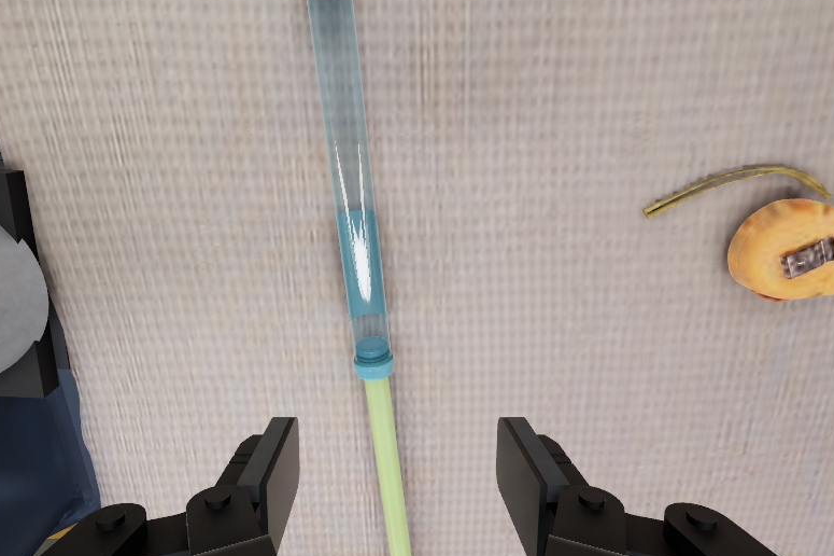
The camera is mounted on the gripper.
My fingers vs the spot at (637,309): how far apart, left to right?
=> 7.5 inches right
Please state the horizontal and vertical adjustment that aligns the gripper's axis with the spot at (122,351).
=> 8.2 inches left, 1.8 inches down
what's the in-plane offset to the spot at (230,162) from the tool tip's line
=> 4.3 inches left, 3.8 inches up
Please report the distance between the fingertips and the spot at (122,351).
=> 12.6 inches
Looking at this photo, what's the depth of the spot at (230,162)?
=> 13.3 inches
